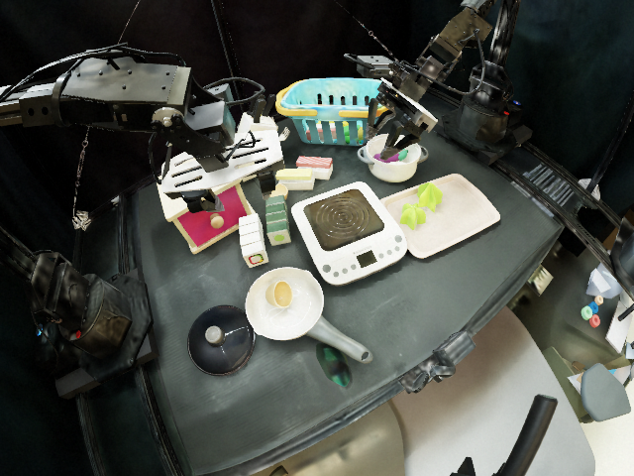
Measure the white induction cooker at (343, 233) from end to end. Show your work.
True size ~ 15.5 cm
Opposite edges: (308, 250), (390, 213)
Size in pixels = sqrt((390 - 308)**2 + (250 - 213)**2) = 90 px
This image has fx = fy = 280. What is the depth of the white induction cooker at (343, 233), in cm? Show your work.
Depth = focal length * true size / size in pixels = 280 * 15.5 / 90 = 48.2 cm
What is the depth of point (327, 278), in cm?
41.7
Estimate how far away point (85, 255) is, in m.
0.557
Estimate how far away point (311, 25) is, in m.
0.629
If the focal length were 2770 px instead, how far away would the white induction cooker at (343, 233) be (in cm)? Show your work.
Depth = focal length * true size / size in pixels = 2770 * 15.5 / 90 = 477.1 cm
